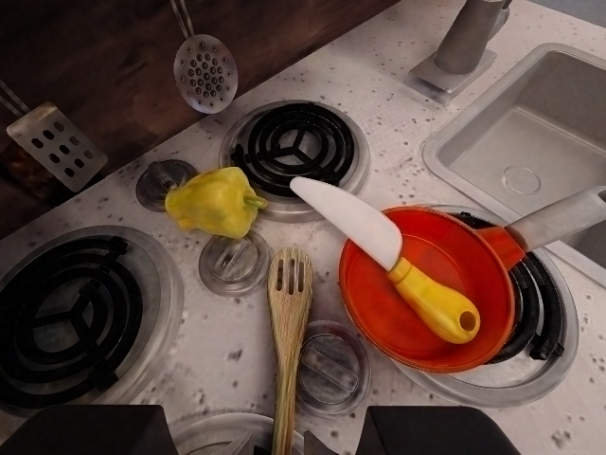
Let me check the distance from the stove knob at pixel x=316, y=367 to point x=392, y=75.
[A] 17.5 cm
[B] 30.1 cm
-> B
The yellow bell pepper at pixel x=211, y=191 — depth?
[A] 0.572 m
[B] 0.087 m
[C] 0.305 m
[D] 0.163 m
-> D
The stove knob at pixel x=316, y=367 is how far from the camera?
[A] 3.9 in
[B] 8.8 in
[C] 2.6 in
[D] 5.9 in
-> D
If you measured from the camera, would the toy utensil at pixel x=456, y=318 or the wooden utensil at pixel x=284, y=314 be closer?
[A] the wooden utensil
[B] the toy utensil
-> B
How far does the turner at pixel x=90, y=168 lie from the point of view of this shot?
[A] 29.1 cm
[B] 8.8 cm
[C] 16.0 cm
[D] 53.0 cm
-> C
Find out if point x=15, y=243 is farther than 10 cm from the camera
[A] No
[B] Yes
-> B
